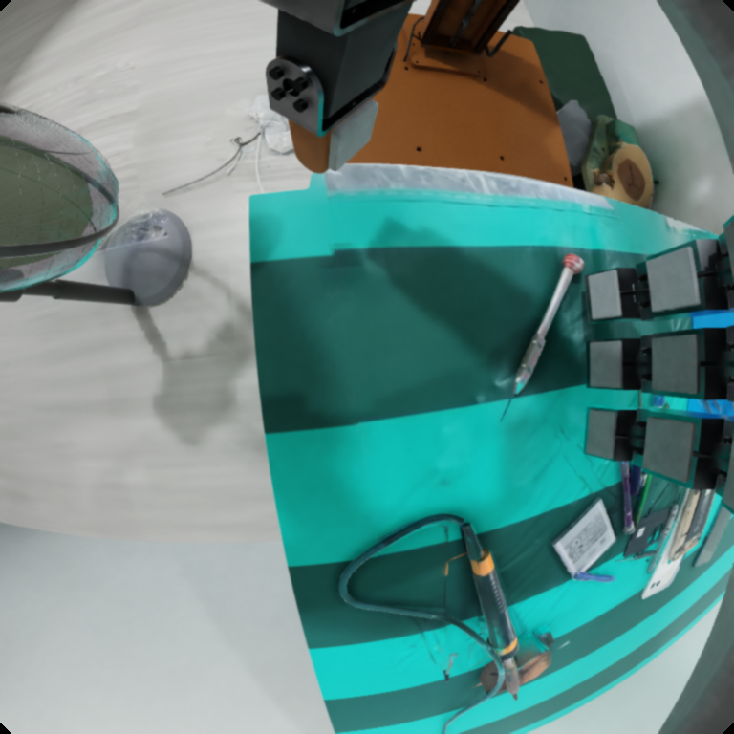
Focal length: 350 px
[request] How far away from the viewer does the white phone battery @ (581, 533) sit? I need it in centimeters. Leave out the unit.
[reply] 22.1
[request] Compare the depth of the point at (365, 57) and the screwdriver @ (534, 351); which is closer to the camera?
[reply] point at (365, 57)
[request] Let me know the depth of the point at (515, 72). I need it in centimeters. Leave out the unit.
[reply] 59.3
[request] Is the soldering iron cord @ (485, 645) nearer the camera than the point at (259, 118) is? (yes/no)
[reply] Yes
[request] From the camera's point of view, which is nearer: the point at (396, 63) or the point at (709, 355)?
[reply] point at (709, 355)
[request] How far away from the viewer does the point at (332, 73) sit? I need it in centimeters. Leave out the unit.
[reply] 6.5
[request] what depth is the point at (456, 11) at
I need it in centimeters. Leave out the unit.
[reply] 42.8
